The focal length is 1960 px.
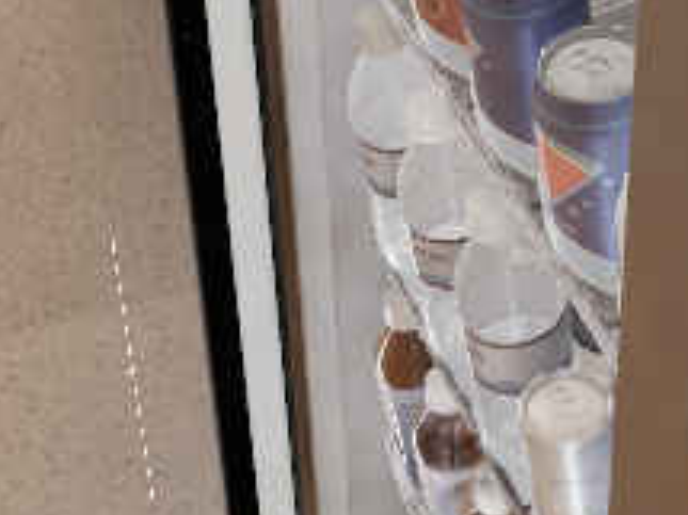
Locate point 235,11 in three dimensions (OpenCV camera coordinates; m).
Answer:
(-0.069, -0.157, 1.236)

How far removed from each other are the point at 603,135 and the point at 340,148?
48.2 centimetres

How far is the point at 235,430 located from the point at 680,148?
1.025 meters

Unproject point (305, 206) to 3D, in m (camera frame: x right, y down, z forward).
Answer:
(-0.027, -0.036, 1.389)

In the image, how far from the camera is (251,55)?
1.266m

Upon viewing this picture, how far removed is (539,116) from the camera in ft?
3.030

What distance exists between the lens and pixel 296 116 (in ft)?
4.375

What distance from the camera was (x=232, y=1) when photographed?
123.2 centimetres

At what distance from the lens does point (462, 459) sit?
1348 mm

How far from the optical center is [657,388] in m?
0.582

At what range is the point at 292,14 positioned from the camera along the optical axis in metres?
1.277

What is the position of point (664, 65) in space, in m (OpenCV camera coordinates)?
(0.084, -0.051, 0.513)

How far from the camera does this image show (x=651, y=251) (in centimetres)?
55.7

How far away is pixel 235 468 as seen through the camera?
154.8 centimetres
